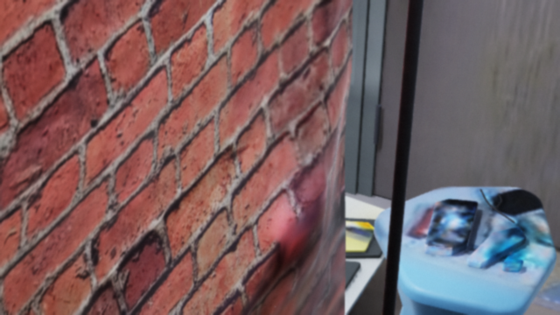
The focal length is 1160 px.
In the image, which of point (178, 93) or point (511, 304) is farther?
point (511, 304)

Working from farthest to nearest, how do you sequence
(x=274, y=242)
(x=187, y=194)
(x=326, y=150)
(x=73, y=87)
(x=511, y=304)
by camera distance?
(x=511, y=304) → (x=326, y=150) → (x=274, y=242) → (x=187, y=194) → (x=73, y=87)

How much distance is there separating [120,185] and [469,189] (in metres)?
1.427

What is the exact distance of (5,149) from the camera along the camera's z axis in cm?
97.5

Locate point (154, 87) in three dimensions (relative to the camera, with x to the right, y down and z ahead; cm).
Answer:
(-13.4, -7.5, 123.4)

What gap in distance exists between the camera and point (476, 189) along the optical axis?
99.56 inches

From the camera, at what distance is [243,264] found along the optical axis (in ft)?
5.196

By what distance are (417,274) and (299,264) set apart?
0.599 m

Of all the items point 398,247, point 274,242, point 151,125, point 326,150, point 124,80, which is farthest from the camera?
point 398,247

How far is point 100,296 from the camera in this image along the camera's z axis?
1.251 meters

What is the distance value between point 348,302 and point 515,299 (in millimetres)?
520

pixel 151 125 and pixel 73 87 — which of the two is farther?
pixel 151 125

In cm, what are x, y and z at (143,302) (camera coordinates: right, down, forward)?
(-15.7, 16.8, 133.9)

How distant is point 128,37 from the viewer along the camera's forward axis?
3.820ft

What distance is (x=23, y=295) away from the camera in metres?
1.101

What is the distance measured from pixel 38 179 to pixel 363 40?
203.8cm

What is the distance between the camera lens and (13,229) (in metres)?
1.033

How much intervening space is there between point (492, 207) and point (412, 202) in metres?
0.169

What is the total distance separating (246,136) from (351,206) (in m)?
1.450

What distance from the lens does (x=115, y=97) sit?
1.147 metres

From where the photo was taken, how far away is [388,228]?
2.408 m

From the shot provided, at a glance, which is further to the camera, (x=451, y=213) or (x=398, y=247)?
(x=451, y=213)

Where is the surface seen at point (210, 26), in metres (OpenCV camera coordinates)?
(-0.081, -0.153, 1.352)
